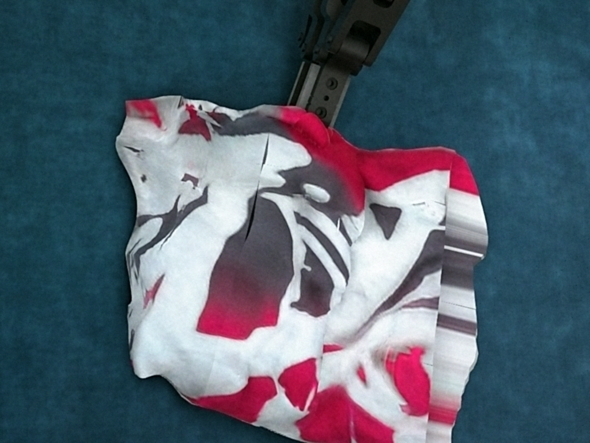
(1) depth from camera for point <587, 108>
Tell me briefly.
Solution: The distance from the camera to point <587, 108> is 26.1 inches.
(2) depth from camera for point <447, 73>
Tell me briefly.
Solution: The distance from the camera to point <447, 73> is 24.7 inches.
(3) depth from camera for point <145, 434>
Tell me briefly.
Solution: The distance from the camera to point <145, 434> is 19.1 inches.
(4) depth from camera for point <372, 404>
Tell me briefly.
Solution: The distance from the camera to point <372, 404> is 18.4 inches.
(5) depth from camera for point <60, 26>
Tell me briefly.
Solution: The distance from the camera to point <60, 26> is 21.2 inches.
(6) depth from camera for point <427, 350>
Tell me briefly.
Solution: The distance from the camera to point <427, 350> is 18.5 inches.
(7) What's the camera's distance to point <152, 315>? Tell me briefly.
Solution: Looking through the camera, point <152, 315> is about 18.7 inches away.
